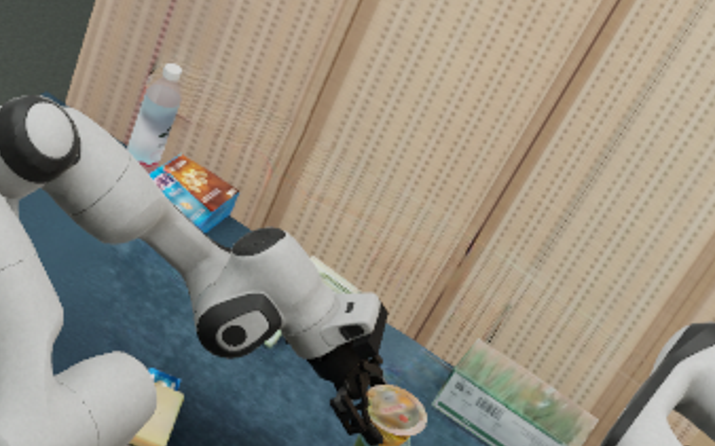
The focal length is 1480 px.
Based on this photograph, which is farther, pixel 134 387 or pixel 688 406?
pixel 134 387

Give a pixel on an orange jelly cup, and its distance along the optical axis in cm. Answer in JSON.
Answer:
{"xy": [405, 419], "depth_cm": 202.0}

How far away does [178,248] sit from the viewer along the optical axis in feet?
6.462

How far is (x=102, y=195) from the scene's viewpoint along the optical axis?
1.787 m

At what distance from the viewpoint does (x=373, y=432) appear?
200.2 cm

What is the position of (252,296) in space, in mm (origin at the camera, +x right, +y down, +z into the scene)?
(-134, 95, 1891)

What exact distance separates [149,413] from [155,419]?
15.44 inches

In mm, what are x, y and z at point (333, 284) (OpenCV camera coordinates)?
(-42, 105, 2521)

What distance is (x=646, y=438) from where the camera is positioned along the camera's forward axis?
1.390 metres

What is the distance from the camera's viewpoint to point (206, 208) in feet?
8.395

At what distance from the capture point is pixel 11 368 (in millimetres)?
1619

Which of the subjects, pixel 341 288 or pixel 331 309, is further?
pixel 341 288

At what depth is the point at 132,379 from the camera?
1713mm

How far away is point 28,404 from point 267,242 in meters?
0.414

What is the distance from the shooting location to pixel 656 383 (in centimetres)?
147.2

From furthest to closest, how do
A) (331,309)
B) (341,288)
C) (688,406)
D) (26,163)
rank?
(341,288)
(331,309)
(26,163)
(688,406)

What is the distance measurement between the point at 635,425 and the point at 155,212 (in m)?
0.704

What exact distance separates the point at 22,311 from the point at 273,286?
376mm
